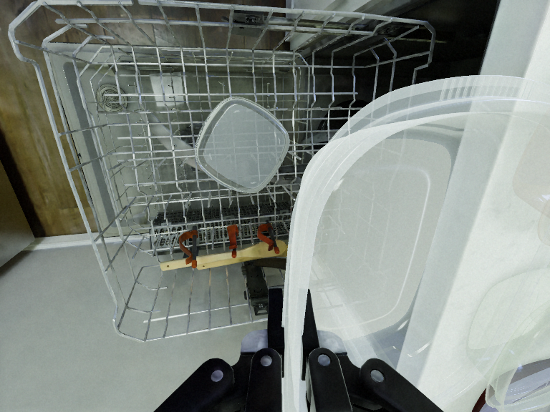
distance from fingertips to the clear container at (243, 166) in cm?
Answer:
about 33.8 cm
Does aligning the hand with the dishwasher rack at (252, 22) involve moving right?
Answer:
nope
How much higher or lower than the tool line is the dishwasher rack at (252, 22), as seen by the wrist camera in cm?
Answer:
up: 20.4 cm
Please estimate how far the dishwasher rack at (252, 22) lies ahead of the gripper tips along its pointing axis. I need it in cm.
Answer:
about 31.1 cm
